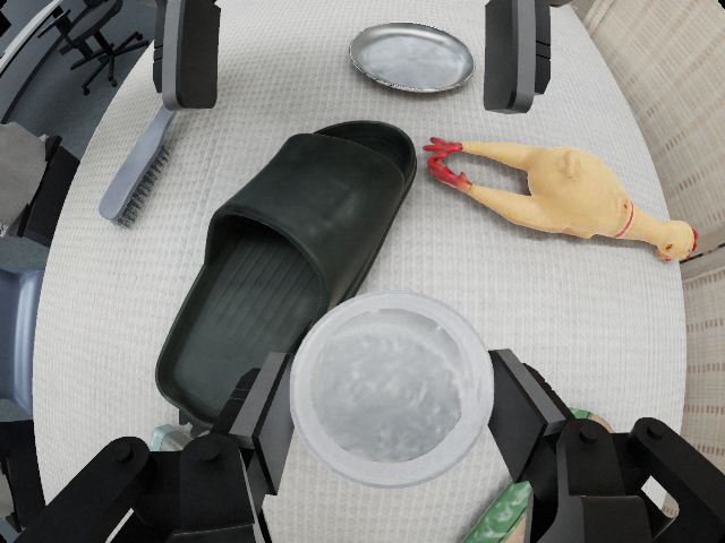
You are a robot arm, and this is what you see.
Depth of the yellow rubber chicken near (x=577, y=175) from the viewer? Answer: Estimated at 0.183 m.
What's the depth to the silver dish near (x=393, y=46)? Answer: Somewhere near 0.295 m.
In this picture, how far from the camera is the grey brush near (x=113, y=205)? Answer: The depth is 0.218 m.
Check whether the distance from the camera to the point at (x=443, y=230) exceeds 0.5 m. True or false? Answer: false
